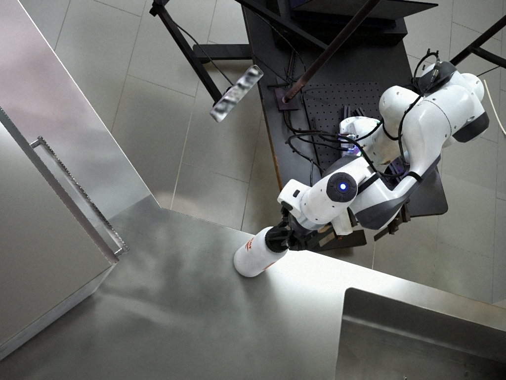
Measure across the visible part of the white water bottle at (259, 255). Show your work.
Real size ≈ 8.9 cm
Opposite edges: (249, 240), (268, 267)
Size in the image = √((268 - 249)² + (267 - 240)²) = 33 px
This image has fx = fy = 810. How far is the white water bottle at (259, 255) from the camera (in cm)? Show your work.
Distance from the camera = focal length · real size / size in the image = 810 · 8.9 / 33 = 218.5 cm
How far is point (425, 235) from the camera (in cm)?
357.4
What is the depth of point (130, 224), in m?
2.229
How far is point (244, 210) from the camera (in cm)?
329.8
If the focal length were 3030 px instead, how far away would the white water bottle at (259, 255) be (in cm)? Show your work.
Distance from the camera = focal length · real size / size in the image = 3030 · 8.9 / 33 = 817.2 cm
